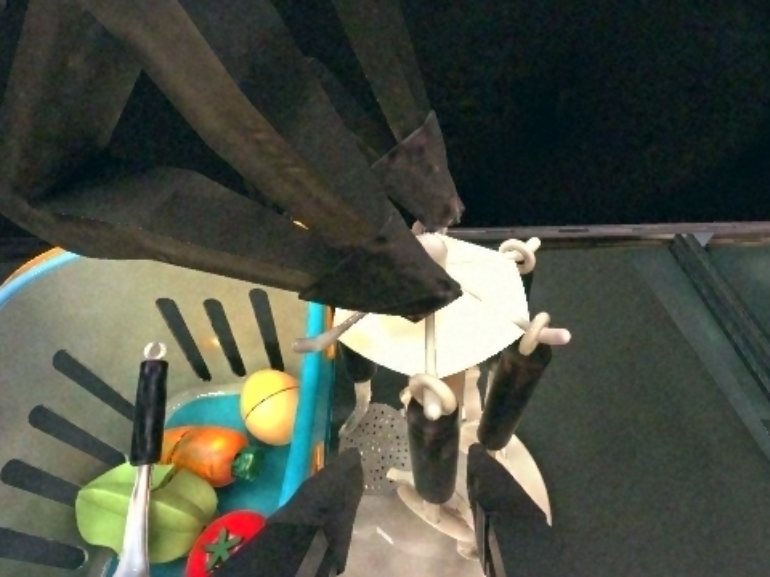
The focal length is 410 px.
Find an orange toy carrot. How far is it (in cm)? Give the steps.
Location: (201, 449)
Edge pixels: (176, 444), (261, 469)
Size in the image = √((261 − 176)² + (469 − 444)²) = 89 px
True size ≈ 5.4 cm
Depth = focal length × true size / size in the image = 410 × 5.4 / 89 = 24.9 cm
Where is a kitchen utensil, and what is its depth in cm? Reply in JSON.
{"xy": [438, 512], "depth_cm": 15.7}
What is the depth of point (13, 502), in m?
0.206
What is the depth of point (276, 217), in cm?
8.4
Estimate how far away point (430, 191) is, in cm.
12.3
